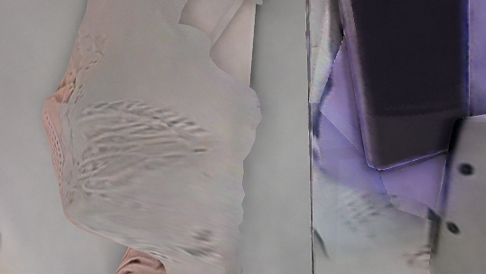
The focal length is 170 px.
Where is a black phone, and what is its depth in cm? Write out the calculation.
Pixel: (402, 34)
Endpoints: (348, 55), (469, 53)
Span in pixels = √((469 − 348)² + (55 − 53)²) = 121 px
Real span ≈ 8.6 cm
Distance from the camera = focal length × real span ÷ span in pixels = 170 × 8.6 ÷ 121 = 12.1 cm
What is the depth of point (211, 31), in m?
0.12
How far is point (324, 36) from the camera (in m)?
0.14
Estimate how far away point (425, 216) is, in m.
0.16
